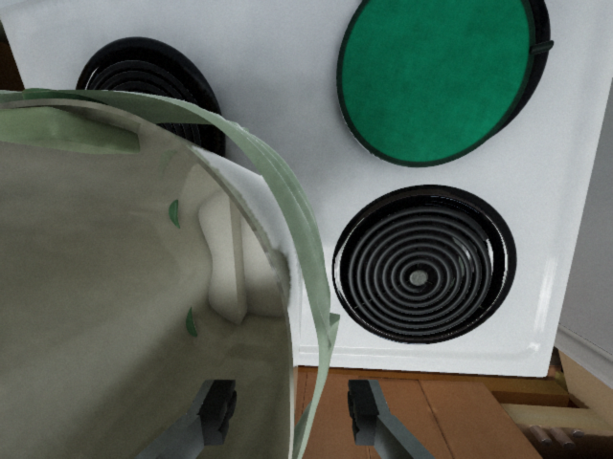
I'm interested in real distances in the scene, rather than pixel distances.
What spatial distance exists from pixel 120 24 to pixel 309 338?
1.752 ft

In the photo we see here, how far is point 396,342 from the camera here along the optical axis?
29.9cm

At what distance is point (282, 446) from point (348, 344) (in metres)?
0.201

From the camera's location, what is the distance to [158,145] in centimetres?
10.4

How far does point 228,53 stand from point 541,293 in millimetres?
526

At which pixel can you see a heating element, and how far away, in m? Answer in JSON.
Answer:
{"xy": [415, 279], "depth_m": 0.263}

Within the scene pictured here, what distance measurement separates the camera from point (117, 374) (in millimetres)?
174

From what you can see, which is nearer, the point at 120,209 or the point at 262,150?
the point at 262,150

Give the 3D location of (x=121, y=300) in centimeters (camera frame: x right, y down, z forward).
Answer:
(-16.5, 6.3, 16.6)

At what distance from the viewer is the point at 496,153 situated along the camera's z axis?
0.226 metres

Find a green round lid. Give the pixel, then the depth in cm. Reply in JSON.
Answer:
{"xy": [394, 63], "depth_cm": 19.8}

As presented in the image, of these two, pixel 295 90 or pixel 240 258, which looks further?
pixel 240 258

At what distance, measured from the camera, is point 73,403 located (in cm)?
14.6

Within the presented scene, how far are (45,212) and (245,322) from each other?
0.809 ft

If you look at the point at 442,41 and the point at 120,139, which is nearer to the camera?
the point at 120,139

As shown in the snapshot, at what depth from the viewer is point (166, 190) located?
0.185 metres

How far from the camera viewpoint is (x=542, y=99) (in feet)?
0.689

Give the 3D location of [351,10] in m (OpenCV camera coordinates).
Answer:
(0.051, -0.253, 0.215)

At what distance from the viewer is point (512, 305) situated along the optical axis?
263 mm
